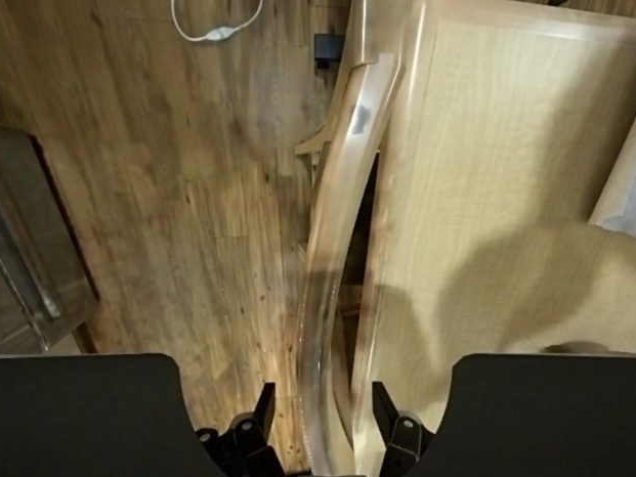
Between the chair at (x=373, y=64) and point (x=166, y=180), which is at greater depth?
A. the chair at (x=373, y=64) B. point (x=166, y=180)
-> B
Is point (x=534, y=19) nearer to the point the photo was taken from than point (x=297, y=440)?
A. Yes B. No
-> A
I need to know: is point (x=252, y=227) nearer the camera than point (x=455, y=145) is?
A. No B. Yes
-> A
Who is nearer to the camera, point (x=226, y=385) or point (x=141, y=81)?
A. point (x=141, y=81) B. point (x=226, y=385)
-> A
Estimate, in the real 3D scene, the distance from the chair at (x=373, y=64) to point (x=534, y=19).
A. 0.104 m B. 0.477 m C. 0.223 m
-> C
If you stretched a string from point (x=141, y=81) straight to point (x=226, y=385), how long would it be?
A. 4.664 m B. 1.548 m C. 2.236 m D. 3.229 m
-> B
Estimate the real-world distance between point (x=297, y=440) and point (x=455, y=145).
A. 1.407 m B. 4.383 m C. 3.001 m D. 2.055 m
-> D
